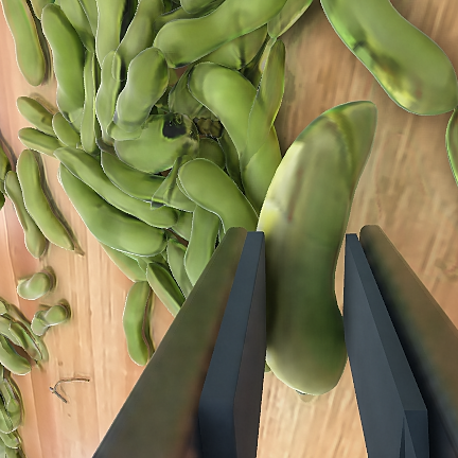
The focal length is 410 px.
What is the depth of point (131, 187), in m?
0.14
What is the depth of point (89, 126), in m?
0.16
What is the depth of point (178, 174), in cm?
12.6
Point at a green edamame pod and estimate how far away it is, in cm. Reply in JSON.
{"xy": [417, 78], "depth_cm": 9.2}
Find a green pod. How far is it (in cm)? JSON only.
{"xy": [310, 360], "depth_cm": 7.5}
